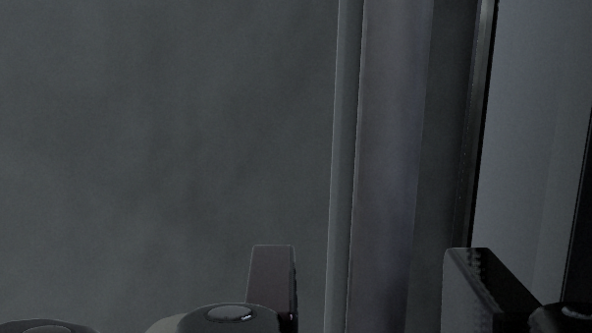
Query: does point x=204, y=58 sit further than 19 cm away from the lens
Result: yes
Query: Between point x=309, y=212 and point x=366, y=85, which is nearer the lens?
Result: point x=366, y=85
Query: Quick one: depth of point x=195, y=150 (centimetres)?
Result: 25.8 cm
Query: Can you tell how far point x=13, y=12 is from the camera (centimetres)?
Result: 21.5 cm
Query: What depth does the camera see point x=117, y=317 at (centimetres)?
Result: 26.0 cm
